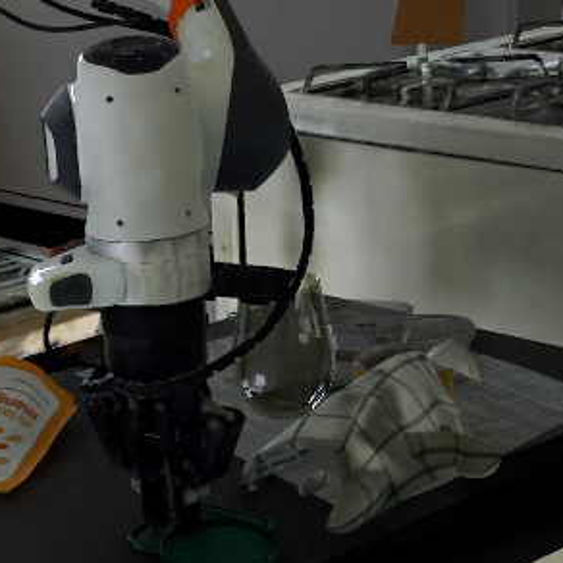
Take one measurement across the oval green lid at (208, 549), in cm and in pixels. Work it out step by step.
Real span ≈ 8.6 cm
Edge pixels: (160, 549), (277, 549)
Span in pixels = 277 − 160 = 117 px
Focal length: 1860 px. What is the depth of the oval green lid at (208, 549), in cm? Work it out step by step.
Distance = focal length × real span ÷ span in pixels = 1860 × 8.6 ÷ 117 = 136.7 cm
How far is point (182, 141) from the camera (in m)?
1.275
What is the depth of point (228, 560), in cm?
134.7
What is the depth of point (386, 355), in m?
1.621
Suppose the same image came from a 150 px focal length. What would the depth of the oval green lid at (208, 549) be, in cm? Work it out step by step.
Distance = focal length × real span ÷ span in pixels = 150 × 8.6 ÷ 117 = 11.0 cm
